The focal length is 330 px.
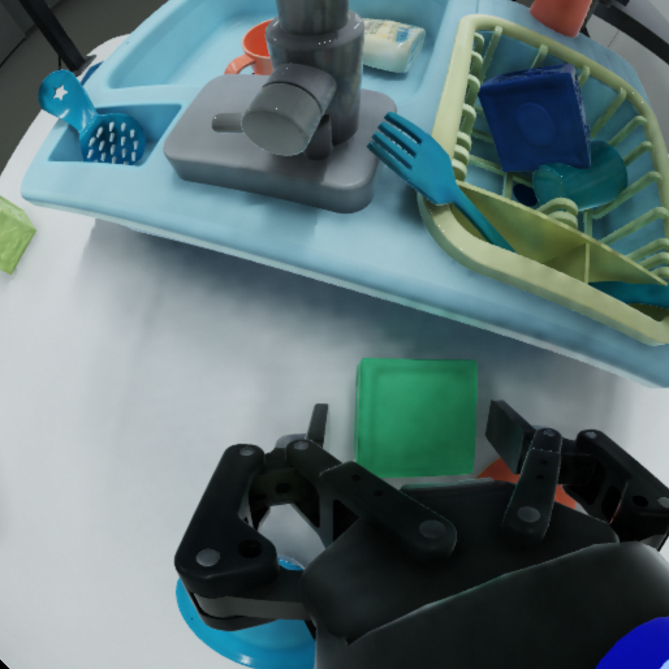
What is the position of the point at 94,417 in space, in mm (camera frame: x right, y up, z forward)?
(-179, -62, 198)

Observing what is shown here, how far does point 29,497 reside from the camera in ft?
0.62

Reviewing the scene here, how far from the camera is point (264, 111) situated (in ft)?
0.20

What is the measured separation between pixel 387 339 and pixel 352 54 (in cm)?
15.8

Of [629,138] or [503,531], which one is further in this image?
[629,138]

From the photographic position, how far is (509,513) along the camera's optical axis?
64 mm

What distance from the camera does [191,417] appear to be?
0.20m

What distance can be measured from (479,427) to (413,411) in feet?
0.25

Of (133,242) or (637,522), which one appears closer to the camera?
(637,522)

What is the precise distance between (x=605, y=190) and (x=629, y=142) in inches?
2.80

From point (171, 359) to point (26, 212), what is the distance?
0.27 meters

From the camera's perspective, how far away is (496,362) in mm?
194

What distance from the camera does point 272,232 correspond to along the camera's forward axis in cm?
10.8

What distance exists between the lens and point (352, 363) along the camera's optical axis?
0.649 feet

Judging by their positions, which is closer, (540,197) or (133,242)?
(540,197)

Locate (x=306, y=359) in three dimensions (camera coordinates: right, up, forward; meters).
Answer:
(-0.017, -0.015, 0.199)

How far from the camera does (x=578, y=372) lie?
19.0cm
